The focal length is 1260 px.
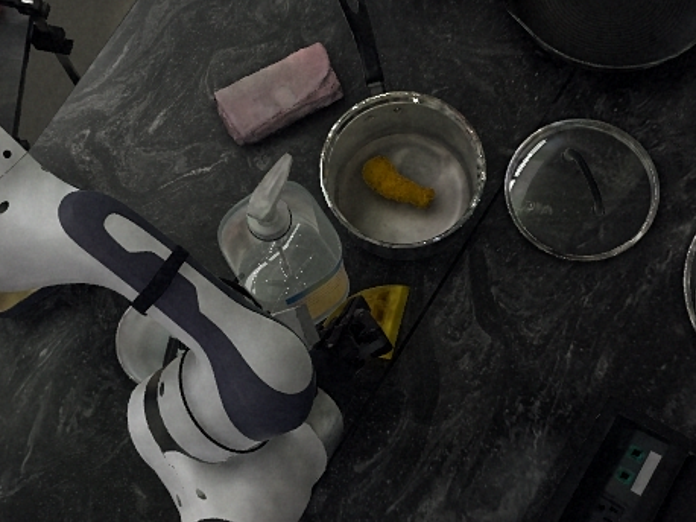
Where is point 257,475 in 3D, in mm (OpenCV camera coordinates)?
(-76, 179, 1062)

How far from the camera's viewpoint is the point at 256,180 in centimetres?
146.2

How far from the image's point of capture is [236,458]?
3.532 feet

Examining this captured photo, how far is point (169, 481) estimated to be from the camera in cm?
105.8

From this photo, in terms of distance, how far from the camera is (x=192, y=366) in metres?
1.03

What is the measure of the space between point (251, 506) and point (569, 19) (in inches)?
29.33

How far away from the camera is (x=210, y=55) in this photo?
1510 millimetres

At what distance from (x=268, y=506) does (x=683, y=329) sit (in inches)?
22.04

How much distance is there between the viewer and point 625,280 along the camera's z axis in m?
1.41

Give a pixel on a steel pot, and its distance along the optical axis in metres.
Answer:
(388, 131), 1.452 metres

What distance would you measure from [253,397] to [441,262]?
1.576 ft

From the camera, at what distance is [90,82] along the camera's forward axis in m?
1.51

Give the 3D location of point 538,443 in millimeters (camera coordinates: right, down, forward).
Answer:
(202, 193, 1362)

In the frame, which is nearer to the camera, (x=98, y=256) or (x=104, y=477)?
(x=98, y=256)

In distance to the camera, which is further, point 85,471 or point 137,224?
point 85,471

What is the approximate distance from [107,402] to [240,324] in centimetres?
44.6

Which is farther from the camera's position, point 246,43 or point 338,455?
point 246,43

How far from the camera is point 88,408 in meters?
1.40
